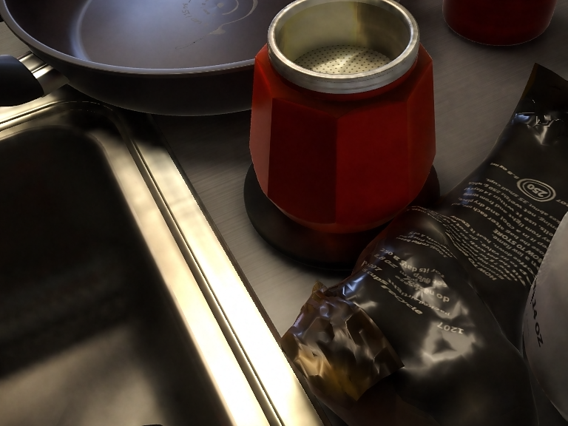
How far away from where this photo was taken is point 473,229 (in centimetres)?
31.8

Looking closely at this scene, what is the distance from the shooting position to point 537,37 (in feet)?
1.508

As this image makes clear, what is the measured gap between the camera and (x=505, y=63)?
1.451 feet

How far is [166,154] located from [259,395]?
0.577ft

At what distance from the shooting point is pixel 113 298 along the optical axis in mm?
541

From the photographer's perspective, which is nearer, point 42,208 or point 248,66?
point 248,66

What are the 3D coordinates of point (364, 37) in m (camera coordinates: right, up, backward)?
(0.042, 0.091, -0.317)

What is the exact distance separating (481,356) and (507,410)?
0.022 meters

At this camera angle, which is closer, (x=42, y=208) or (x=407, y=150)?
(x=407, y=150)

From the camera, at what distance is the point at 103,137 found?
419 mm

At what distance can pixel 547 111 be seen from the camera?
0.365 meters

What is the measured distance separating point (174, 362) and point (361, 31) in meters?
0.299

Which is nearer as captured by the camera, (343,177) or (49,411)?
(343,177)

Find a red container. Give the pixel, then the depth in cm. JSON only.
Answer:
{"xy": [333, 141], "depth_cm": 27.8}

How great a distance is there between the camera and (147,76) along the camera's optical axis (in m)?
0.365

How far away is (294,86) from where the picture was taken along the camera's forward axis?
274 millimetres

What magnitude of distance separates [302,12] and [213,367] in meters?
0.183

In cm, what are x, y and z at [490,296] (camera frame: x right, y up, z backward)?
(9.5, -3.8, -28.1)
